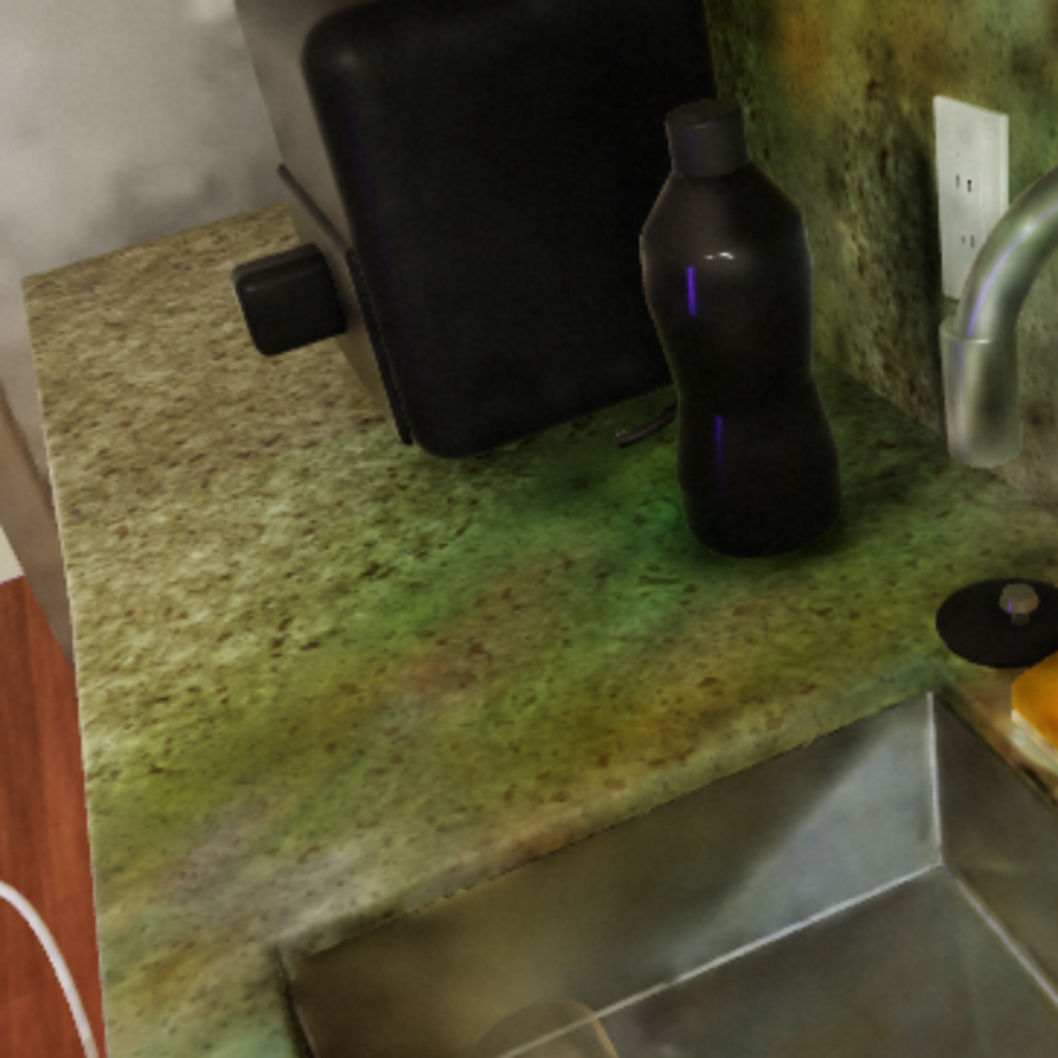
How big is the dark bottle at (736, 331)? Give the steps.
Real span ≈ 24.5 cm
Edges: (715, 177), (769, 557)
Span in the image = sqrt((769 - 715)^2 + (557 - 177)^2) = 384 px
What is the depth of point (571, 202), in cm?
103.1
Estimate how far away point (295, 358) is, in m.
1.355
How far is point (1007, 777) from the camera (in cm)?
78.6
